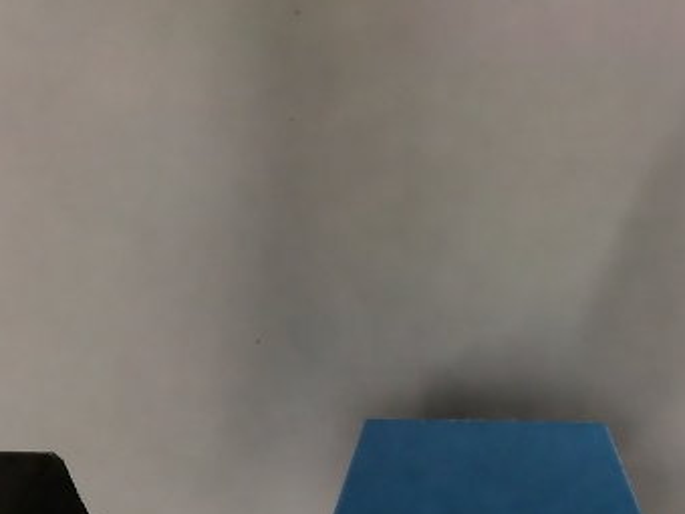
The distance from the camera to the point at column 383, row 111 comes out to 6.7 inches.
The estimated depth of the point at column 277, row 218 from the camera is 7.0 inches.
The point at column 335, row 206 is at a depth of 6.9 inches.
The distance from the camera to the point at column 234, row 49 comes out to 6.8 inches.
The distance between the lens and the point at column 359, row 45 is 6.7 inches.
The point at column 135, row 367 lies at roughly 7.5 inches from the camera.
Measured from the camera, the point at column 581, row 206 is 6.6 inches away.
